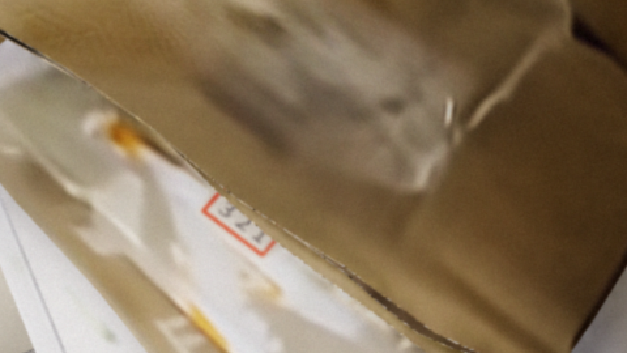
### Need depth of the point at (459, 169) from the camera. In centimeters, please.
Approximately 20.5 cm

### What's the depth to the point at (16, 107) (centimeters)?
Approximately 24.4 cm

### Can you tell how far the point at (277, 235) is from the camera (centimeters)?
Approximately 22.6 cm

### For this image, is the point at (302, 37) less than 40 cm away from the camera?
Yes

